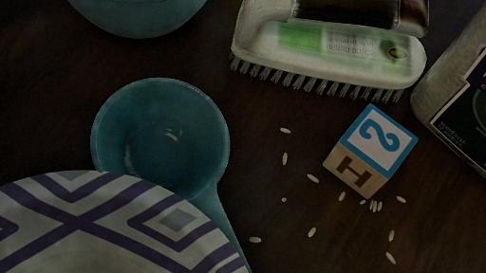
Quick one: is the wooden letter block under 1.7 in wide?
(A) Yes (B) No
(A)
